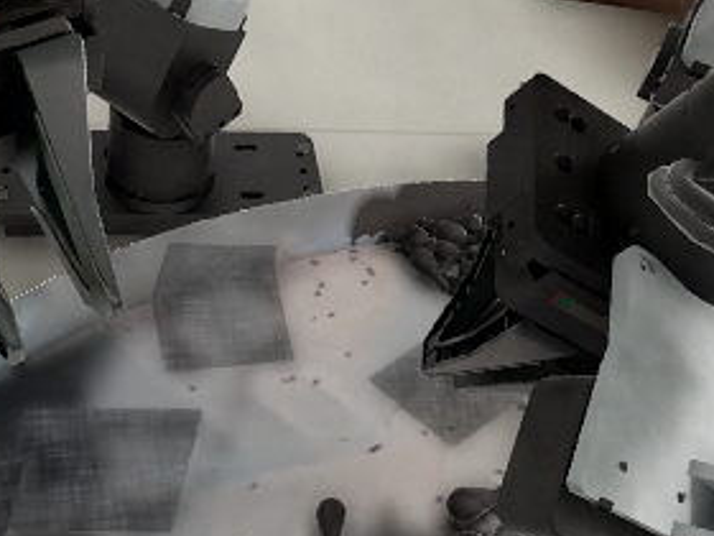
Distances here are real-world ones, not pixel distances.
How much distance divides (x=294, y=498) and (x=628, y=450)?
18.4 cm

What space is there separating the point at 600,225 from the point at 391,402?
17.5 cm

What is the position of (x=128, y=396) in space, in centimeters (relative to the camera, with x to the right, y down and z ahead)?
(-8.8, 5.0, 45.9)

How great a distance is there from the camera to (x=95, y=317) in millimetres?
478

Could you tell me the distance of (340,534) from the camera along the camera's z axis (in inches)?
16.86

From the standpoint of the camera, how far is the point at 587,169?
0.332 meters

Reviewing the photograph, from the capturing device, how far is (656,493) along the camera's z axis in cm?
29.0

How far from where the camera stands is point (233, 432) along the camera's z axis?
457 millimetres

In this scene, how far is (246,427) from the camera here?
1.505ft

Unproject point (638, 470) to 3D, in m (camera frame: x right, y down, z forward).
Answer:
(0.068, 0.048, 0.288)

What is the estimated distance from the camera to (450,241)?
526 mm

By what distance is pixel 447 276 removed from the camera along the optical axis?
51.7 centimetres

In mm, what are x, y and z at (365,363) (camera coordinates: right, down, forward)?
(4, 39, 487)

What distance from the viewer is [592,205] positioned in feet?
1.067
